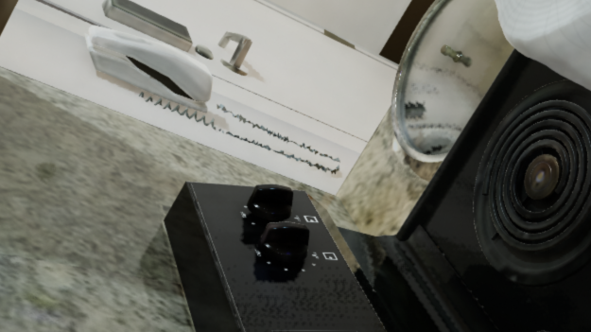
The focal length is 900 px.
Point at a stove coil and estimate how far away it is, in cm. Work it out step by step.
Location: (543, 186)
Edge pixels: (509, 244), (579, 106)
Span in the image = √((579 − 509)² + (244 − 106)²) = 155 px
True span ≈ 16.1 cm
Distance = focal length × true span / span in the image = 900 × 16.1 / 155 = 93.5 cm
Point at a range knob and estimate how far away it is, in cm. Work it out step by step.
Location: (271, 201)
Edge pixels: (249, 198), (292, 205)
Span in the image = √((292 − 249)² + (205 − 198)²) = 44 px
True span ≈ 4.6 cm
Distance = focal length × true span / span in the image = 900 × 4.6 / 44 = 94.1 cm
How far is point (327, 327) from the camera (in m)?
0.80
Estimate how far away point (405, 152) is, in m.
1.29
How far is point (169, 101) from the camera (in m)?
1.39
